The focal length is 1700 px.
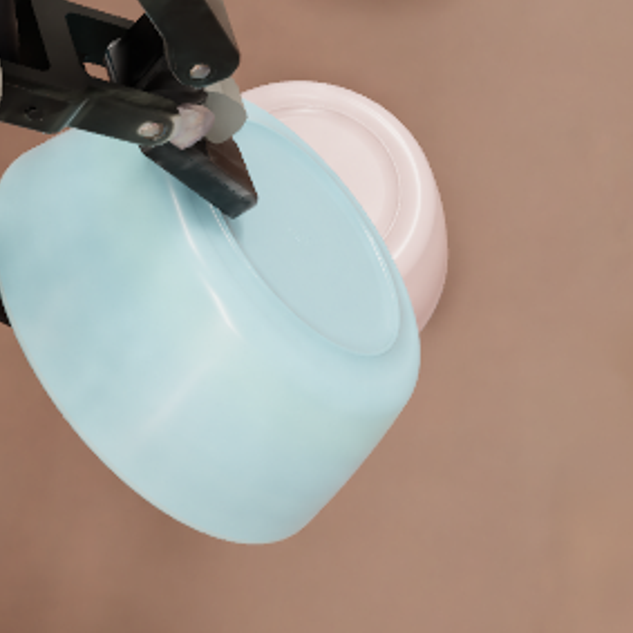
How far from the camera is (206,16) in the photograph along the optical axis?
0.329m

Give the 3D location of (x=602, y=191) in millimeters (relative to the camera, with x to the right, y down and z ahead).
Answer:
(116, -51, 686)

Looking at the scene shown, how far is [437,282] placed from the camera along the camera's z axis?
0.646 meters

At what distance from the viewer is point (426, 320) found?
65.1 centimetres

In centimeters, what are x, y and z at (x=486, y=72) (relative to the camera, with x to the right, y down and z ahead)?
(7.1, -10.2, 70.5)

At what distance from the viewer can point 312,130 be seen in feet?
2.069

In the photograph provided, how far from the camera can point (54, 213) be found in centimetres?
39.3

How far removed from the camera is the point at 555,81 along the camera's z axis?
706mm

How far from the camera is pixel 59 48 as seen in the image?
0.340 metres

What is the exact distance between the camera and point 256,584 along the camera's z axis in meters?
0.608

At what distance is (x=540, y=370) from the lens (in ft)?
2.137

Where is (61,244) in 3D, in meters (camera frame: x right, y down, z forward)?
(-0.058, -0.016, 0.388)
